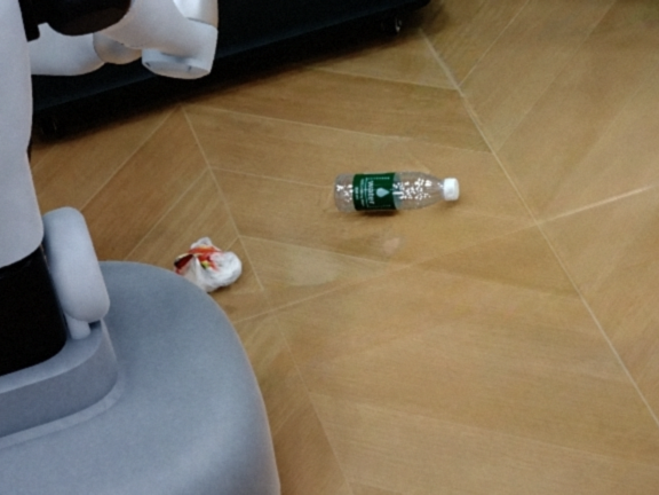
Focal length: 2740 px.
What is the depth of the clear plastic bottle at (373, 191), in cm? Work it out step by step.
Physical size ~ 16.2 cm
Endpoints: (334, 193), (443, 189)
Apparent size = sqrt((443 - 334)**2 + (193 - 189)**2) = 109 px
Depth = focal length * physical size / apparent size = 2740 * 16.2 / 109 = 407.2 cm
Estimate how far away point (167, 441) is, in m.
3.270
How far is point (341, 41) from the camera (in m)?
4.422
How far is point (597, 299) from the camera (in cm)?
377.2
